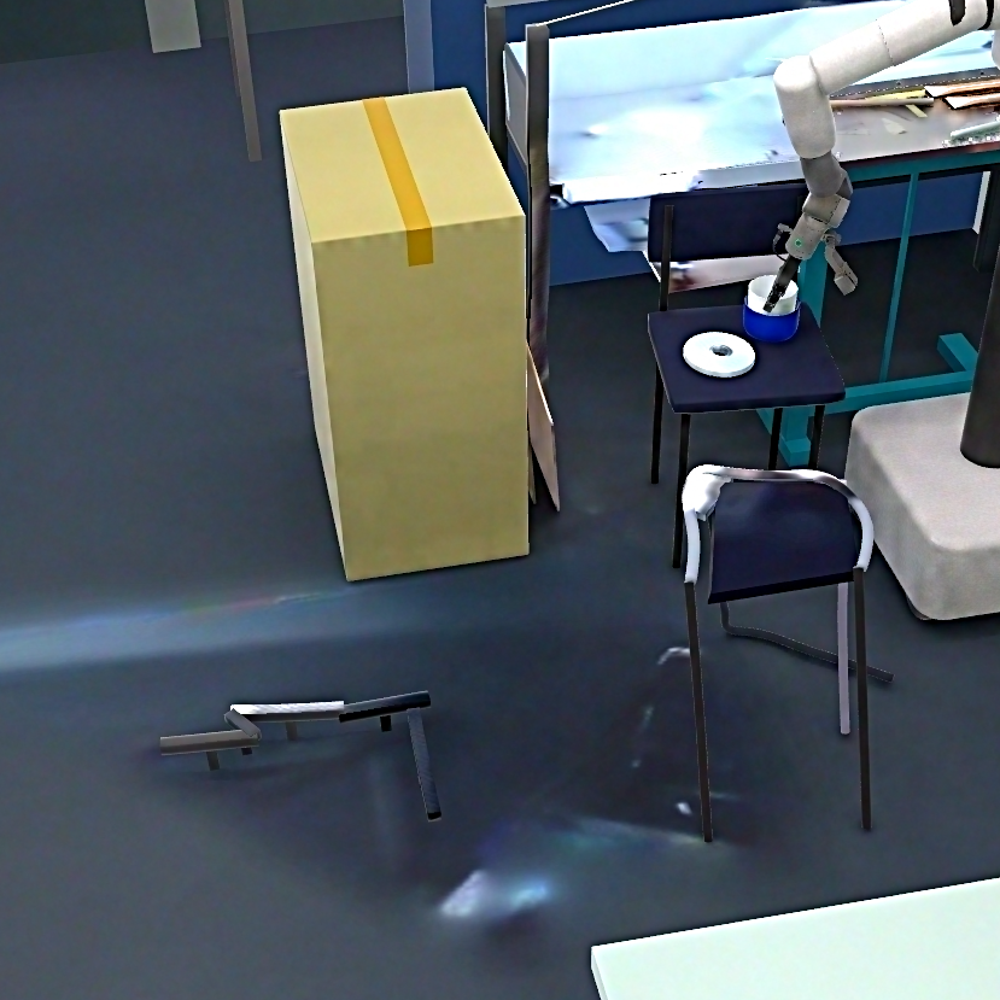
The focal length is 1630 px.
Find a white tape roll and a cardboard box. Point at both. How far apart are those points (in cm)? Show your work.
White tape roll: at (701, 350), depth ≈ 342.5 cm
Cardboard box: at (407, 477), depth ≈ 352.3 cm
Gap in the image plane ≈ 67.1 cm
Depth gap = 352.3 − 342.5 = 9.8 cm
Distance = √(gap in the image plane² + depth gap²) = √(67.1² + 9.8²) = 67.8 cm
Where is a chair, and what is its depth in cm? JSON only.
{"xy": [697, 212], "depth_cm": 343.9}
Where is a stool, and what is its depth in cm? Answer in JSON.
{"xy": [805, 553], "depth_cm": 287.3}
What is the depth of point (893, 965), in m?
1.917
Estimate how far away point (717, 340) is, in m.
3.450
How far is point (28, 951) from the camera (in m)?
2.950
